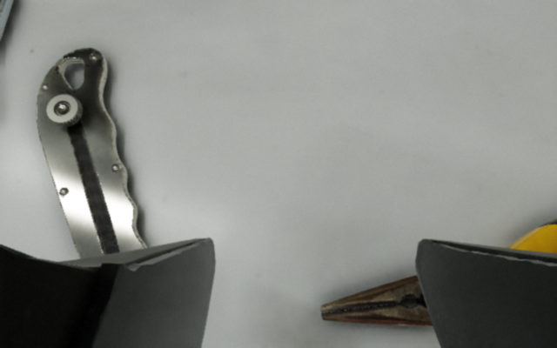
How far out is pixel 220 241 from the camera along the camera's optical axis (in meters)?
0.186

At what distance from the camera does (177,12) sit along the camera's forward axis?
0.707 feet

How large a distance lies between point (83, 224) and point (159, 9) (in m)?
0.115

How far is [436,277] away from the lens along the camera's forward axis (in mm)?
108

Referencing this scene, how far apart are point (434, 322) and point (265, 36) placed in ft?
0.520

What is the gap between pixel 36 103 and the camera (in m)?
0.199

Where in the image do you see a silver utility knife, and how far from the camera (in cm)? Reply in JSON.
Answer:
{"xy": [69, 144], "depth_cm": 18.6}

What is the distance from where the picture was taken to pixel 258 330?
17.6 centimetres

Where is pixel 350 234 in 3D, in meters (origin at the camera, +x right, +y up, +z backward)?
(0.032, -0.027, -0.189)

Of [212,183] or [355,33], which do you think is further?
[355,33]

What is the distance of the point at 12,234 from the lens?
18.3cm

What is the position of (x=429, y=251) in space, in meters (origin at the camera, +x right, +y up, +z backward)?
(0.041, -0.021, -0.112)

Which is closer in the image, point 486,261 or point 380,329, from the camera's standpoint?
point 486,261

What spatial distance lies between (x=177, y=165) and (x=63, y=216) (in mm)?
55

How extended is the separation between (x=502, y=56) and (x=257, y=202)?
0.148 m

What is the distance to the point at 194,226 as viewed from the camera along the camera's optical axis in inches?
7.36

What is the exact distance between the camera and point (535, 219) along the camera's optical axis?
19.4 cm
